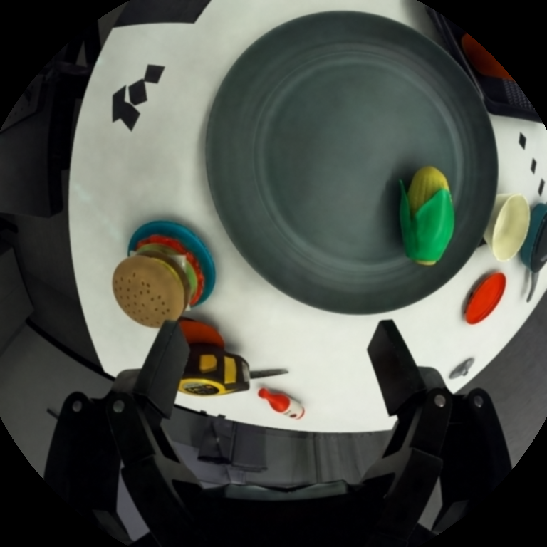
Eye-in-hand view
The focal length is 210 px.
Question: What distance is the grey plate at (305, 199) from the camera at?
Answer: 15.6 cm

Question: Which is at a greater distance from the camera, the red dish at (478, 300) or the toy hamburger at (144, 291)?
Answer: the red dish

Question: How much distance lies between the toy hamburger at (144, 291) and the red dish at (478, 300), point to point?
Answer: 40.6 cm

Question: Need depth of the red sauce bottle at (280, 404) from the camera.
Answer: 29.5 cm

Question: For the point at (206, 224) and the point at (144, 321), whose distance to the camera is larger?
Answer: the point at (206, 224)

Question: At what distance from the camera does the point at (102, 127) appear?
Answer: 12.3 cm

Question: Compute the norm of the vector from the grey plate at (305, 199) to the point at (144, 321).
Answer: 16.2 cm

